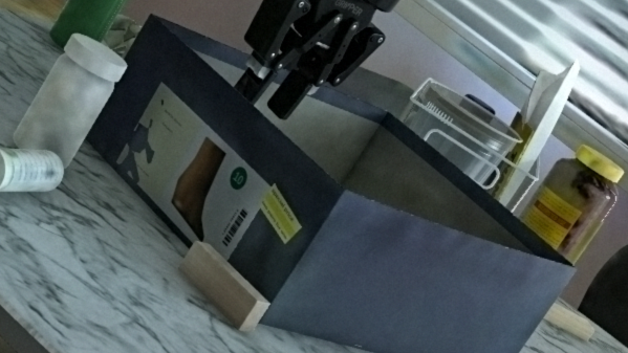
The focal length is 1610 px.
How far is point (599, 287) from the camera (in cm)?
275.2
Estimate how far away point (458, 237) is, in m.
1.190
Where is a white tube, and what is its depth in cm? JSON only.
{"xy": [13, 164], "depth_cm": 104.6}
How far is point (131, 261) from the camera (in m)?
1.099
